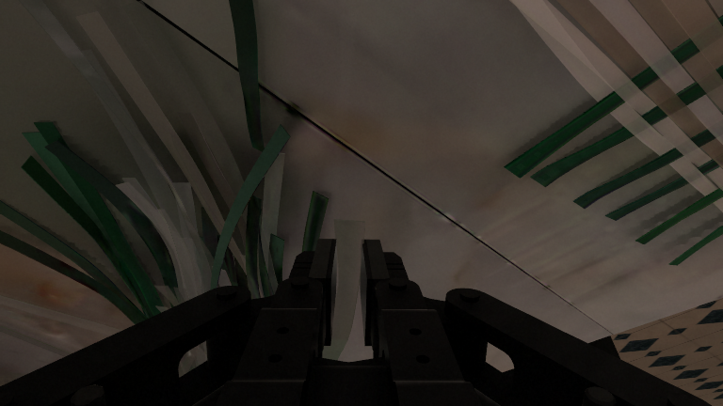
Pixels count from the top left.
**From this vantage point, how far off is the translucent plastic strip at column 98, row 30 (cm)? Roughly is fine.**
17 cm.

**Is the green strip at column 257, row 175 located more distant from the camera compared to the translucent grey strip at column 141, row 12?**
Yep.

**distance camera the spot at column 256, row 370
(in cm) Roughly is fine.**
7 cm.

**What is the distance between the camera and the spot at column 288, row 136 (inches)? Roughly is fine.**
8 in.

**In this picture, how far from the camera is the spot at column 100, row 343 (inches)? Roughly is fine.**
3 in.

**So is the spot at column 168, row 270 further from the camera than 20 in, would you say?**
Nope.

